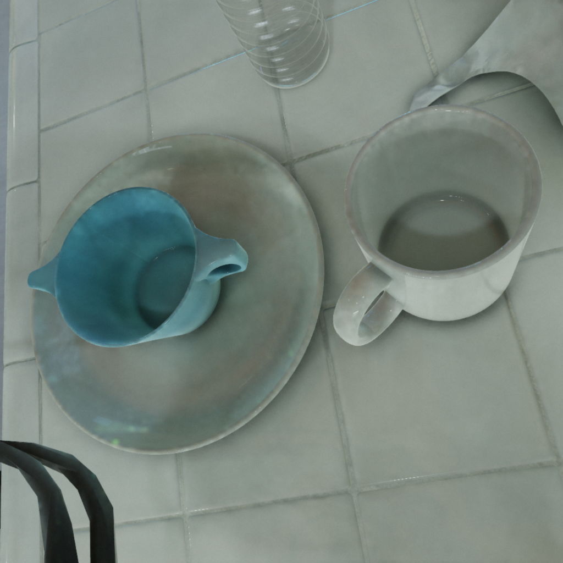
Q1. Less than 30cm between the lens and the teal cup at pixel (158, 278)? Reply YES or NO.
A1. NO.

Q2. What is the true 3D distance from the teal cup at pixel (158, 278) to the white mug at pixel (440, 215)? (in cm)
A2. The teal cup at pixel (158, 278) and the white mug at pixel (440, 215) sit about 19.6cm from each other.

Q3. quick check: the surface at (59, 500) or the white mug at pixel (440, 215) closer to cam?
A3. Of the surface at (59, 500) and the white mug at pixel (440, 215), the one in front from the camera's view is the surface at (59, 500).

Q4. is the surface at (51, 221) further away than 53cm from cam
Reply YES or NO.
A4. NO.

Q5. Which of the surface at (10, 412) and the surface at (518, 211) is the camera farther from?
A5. When the surface at (10, 412) and the surface at (518, 211) are compared by camera distance, the farther is the surface at (10, 412).

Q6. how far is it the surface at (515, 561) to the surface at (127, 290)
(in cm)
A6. Measured in 3D, the distance from the surface at (515, 561) to the surface at (127, 290) is 28.4cm.

